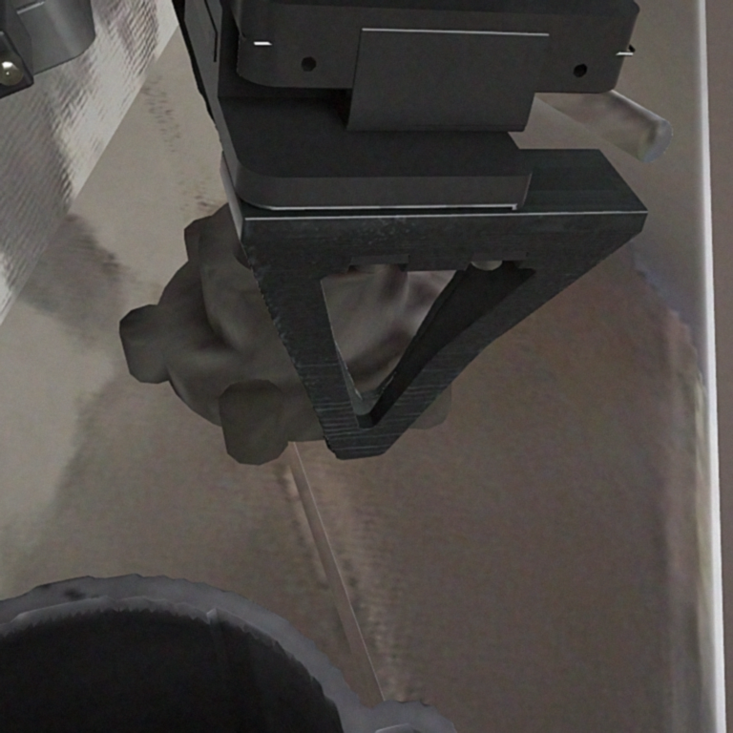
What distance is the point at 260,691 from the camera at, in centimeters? 16.7
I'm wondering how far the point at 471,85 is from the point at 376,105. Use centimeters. 1.5
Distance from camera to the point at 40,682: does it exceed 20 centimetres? No.
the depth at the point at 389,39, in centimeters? 16.3
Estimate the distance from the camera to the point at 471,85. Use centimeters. 17.1
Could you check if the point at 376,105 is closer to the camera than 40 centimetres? Yes.
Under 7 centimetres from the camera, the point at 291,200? No.
